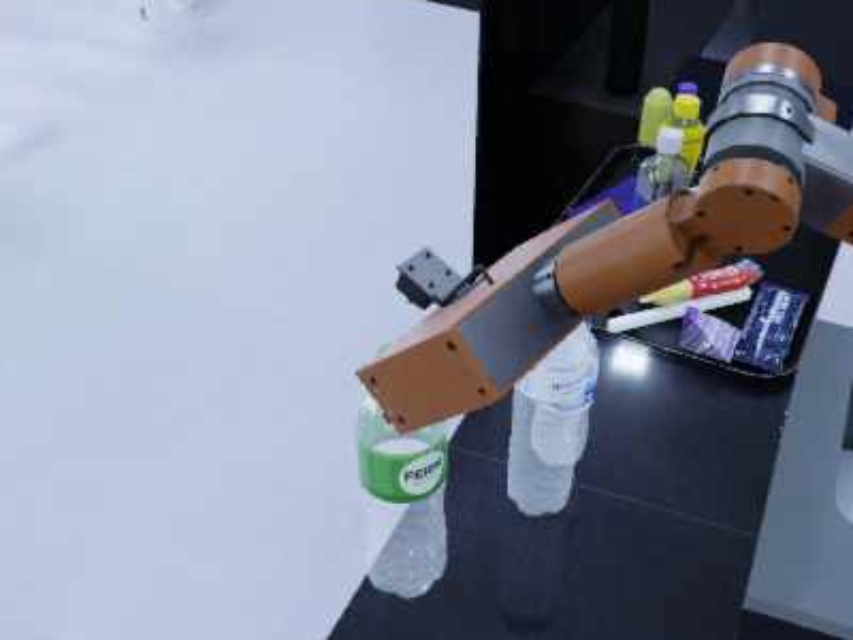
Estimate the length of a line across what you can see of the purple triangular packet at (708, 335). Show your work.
Actual size ≈ 6.3 cm
Edge pixels: (682, 325), (735, 345)
Size in the image = √((735 - 682)² + (345 - 325)²) = 57 px
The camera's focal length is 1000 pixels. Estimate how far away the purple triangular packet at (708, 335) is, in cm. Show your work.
Distance from the camera = focal length × actual size / size in the image = 1000 × 6.3 / 57 = 110.5 cm
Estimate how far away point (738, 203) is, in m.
0.433
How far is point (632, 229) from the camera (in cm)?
47.1
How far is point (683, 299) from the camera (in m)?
1.156
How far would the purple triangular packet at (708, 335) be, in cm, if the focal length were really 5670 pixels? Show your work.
Distance from the camera = focal length × actual size / size in the image = 5670 × 6.3 / 57 = 626.7 cm
